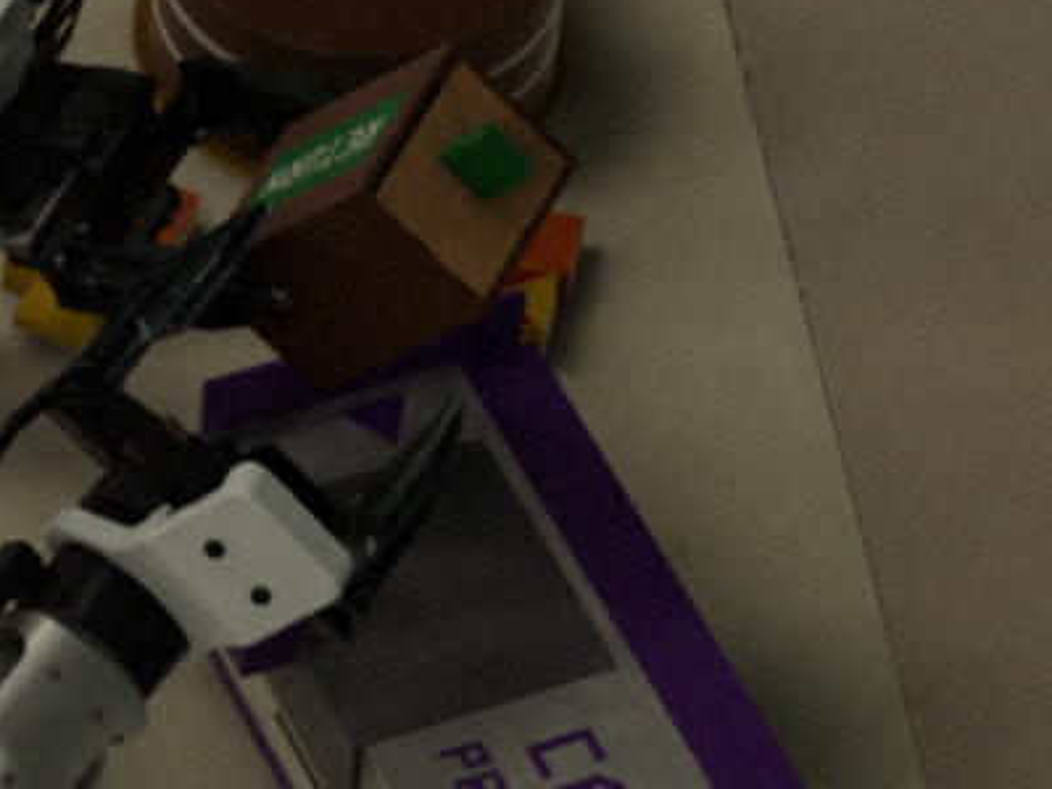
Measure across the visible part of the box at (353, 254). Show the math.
Actual span ≈ 11.1 cm
Opposite edges: (267, 345), (508, 94)
Span in the image = √((508 - 267)² + (345 - 94)²) = 348 px
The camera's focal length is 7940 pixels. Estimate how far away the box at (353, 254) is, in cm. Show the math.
Depth = focal length × actual span / span in the image = 7940 × 11.1 / 348 = 253.3 cm
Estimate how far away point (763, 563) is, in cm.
259.1
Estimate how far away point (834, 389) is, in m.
2.64
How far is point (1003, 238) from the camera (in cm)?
269.4
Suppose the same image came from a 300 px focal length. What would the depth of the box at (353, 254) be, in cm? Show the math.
Depth = focal length × actual span / span in the image = 300 × 11.1 / 348 = 9.6 cm
